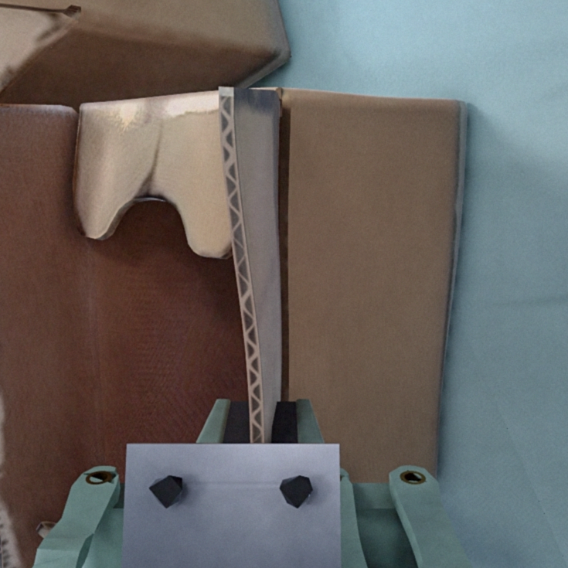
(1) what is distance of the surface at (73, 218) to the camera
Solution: Around 0.271 metres.
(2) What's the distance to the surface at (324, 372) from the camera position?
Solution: That's 0.241 metres.
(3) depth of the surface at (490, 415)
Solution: It's about 0.324 metres away.
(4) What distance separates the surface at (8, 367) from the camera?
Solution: I'd say 0.252 metres.
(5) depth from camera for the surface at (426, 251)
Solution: The camera is 0.288 metres from the surface at (426, 251).
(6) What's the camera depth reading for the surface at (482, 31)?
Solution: Somewhere near 0.293 metres.
